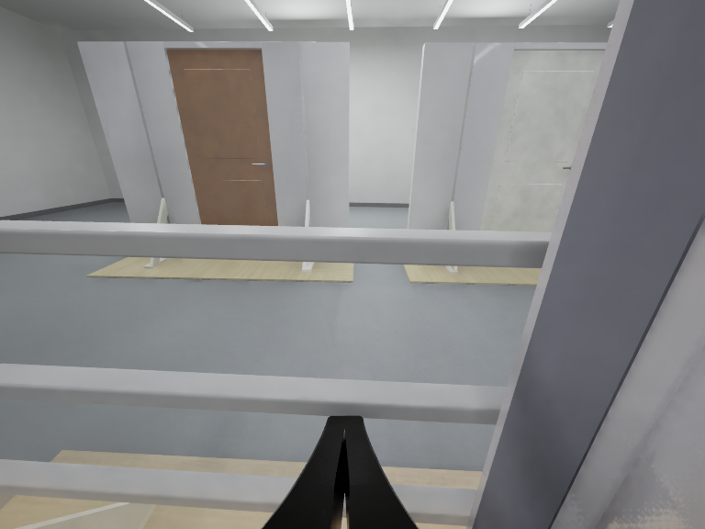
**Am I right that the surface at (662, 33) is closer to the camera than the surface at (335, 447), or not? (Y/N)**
Y.

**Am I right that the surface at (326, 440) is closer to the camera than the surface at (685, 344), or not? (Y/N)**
N.

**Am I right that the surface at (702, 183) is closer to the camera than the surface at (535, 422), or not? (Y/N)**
Y.

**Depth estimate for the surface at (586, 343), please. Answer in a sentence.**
Relative to the camera, the surface at (586, 343) sits at a depth of 4.8 centimetres.

